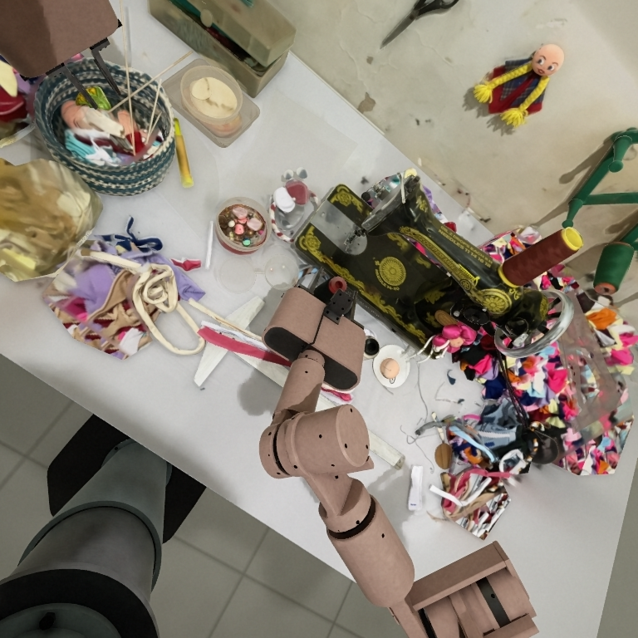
nearer the camera? the dark red thread cone or the rag doll at (518, 95)
[1] the dark red thread cone [2] the rag doll
[1]
How wide is the dark red thread cone, for grasping purposes?
[1] 0.021 metres [2] 0.043 metres [3] 0.090 metres [4] 0.186 metres
[2]
